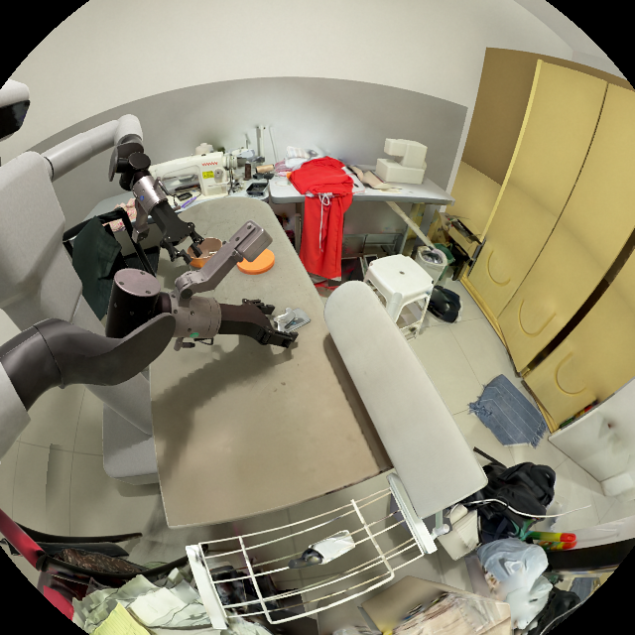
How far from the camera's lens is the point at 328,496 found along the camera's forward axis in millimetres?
989

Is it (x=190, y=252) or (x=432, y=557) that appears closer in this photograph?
(x=190, y=252)

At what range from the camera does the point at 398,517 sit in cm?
70.9

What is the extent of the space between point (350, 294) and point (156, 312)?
0.276m

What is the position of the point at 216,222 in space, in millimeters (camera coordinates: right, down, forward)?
(-304, -286, 740)

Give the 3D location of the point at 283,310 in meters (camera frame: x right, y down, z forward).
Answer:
(-0.066, -0.014, 0.518)

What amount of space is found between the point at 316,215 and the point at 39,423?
2149mm

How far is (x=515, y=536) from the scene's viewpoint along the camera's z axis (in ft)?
1.990

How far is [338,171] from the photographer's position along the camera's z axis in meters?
1.227

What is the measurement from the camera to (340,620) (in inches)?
17.28

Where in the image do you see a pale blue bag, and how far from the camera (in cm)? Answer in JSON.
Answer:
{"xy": [497, 558], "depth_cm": 50.8}

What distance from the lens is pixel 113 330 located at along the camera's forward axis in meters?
0.243

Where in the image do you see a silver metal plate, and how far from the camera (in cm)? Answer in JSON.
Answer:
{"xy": [296, 317], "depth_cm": 50.1}

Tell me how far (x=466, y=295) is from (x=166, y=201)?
2.059 metres

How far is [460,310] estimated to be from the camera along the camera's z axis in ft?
5.829

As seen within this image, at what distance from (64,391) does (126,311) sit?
68.74 inches

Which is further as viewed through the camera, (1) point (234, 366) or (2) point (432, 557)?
(2) point (432, 557)

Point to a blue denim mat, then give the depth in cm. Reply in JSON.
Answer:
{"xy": [507, 413], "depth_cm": 123.5}

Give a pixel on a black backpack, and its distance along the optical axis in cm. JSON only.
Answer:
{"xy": [537, 490], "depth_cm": 67.8}

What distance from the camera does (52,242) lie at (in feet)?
1.120

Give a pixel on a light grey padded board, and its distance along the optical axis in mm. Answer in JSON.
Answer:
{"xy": [375, 359], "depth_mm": 351}

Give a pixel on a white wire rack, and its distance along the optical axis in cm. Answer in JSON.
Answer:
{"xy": [201, 572], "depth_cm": 22.5}

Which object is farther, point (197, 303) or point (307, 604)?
point (307, 604)
